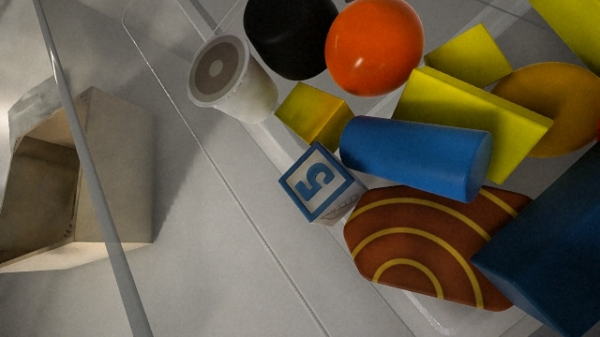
Compute the depth of the spot at pixel [547, 271] in camera coordinates. Reply in plain English.
Relative to the camera, the spot at pixel [547, 271] sits at a depth of 84 millimetres.

300 millimetres: is the block near [335, 194] farther than that from the camera? Yes or no?
no

In terms of distance to the camera, which is greater: the blue cylinder near [381, 143] or the coffee pod near [217, 60]? Reply in plain English.
Of the blue cylinder near [381, 143] and the coffee pod near [217, 60], the one sitting further away is the coffee pod.

Please report the distance between the lens and the toy orange near [373, 54]. Reply in plain English.
The z-distance from the camera to the toy orange near [373, 54] is 128 millimetres.

depth from camera for the spot at pixel [44, 309]
Reply in plain English.
By my estimate, the spot at pixel [44, 309] is 295 millimetres from the camera.

How far would I have to move to get from the coffee pod near [217, 60] to the toy orange near [373, 54] in a straight line? Reply in plain English.
A string stretched from the coffee pod near [217, 60] to the toy orange near [373, 54] would measure 94 millimetres.

What is the depth value of the spot at pixel [420, 253]? Reply in plain English.
The camera sees the spot at pixel [420, 253] at a depth of 125 millimetres.

From the viewpoint of this shot, is the spot at pixel [36, 311] under 670 millimetres away? Yes or no?
yes

